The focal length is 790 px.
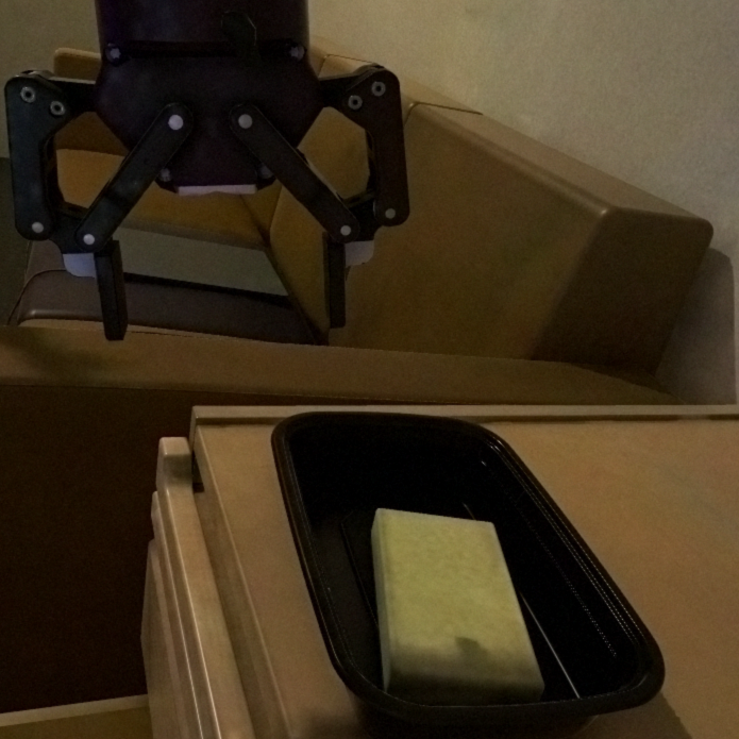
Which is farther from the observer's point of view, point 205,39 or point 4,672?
point 4,672

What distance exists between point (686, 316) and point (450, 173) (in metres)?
0.370

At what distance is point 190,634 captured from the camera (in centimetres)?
40.4

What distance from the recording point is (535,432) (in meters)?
0.593

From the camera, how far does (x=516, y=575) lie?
16.80 inches

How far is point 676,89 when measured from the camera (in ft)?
3.059

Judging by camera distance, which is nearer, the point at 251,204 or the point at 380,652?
the point at 380,652

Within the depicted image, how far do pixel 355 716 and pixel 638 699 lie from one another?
0.112 meters

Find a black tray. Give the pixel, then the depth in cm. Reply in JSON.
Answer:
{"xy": [329, 513], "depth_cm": 45.1}

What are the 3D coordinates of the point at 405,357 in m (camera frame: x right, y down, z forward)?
(0.035, -0.011, 0.766)

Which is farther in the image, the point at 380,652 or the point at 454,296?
the point at 454,296

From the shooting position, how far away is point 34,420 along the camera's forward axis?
60.1cm

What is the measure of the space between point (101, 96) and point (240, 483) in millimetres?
243

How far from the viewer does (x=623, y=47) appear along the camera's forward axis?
40.46 inches

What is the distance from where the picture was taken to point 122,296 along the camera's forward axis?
13.05 inches

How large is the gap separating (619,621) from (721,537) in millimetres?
193

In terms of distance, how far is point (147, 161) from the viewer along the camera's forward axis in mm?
291

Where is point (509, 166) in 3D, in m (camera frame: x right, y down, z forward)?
(0.171, -0.247, 0.968)
